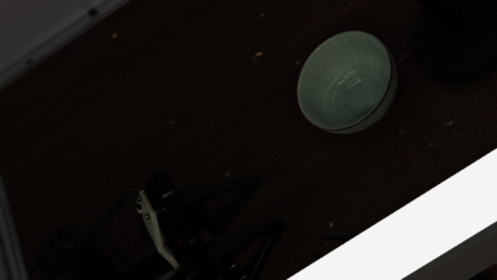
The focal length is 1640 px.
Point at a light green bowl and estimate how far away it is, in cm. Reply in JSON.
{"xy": [347, 66], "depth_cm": 172.9}
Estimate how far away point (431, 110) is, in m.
1.683
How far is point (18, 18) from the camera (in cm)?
200.2
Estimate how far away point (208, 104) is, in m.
1.844
